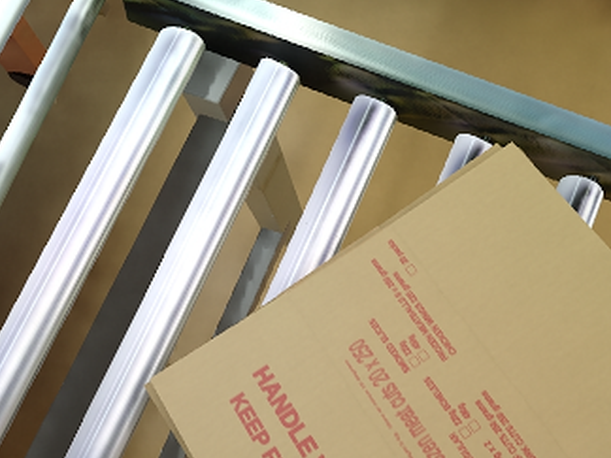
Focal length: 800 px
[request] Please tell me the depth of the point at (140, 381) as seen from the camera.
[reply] Estimated at 26.8 in.
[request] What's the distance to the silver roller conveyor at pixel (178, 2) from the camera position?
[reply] Around 29.3 in.
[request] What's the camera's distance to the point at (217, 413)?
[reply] The depth is 24.5 in.
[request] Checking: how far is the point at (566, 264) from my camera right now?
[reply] About 24.5 in from the camera.
